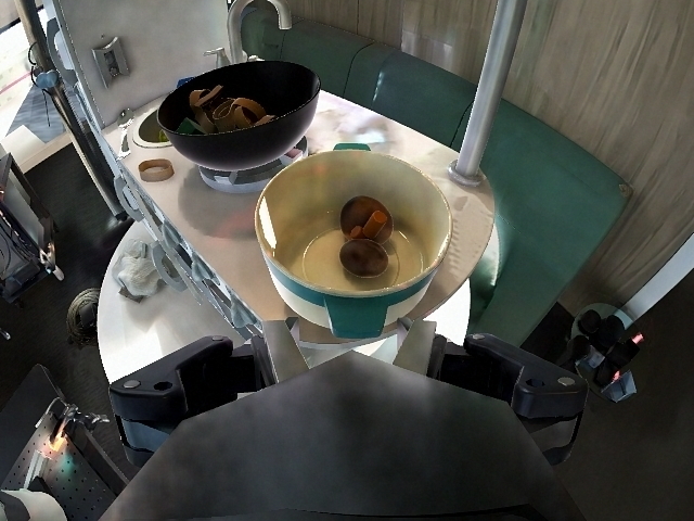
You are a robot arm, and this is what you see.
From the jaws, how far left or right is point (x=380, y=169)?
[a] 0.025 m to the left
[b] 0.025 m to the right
[b]
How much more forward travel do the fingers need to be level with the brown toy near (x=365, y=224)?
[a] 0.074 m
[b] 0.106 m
[a]
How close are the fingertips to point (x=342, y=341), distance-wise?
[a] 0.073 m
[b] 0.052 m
[a]
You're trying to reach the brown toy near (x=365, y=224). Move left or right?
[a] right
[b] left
[a]
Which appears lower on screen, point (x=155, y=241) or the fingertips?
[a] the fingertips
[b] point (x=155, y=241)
[a]
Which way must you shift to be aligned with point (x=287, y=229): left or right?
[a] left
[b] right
[a]
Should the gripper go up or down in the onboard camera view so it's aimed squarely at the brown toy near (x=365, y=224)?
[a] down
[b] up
[b]
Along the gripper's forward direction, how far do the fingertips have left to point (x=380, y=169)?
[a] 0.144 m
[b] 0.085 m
[b]
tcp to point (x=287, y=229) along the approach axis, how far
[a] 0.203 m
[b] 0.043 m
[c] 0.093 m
[c]
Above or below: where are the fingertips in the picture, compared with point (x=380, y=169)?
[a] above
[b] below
[b]
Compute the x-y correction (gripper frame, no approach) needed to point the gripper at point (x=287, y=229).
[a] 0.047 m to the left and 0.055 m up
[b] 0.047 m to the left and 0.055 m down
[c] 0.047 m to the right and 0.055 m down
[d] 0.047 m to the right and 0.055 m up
[a]
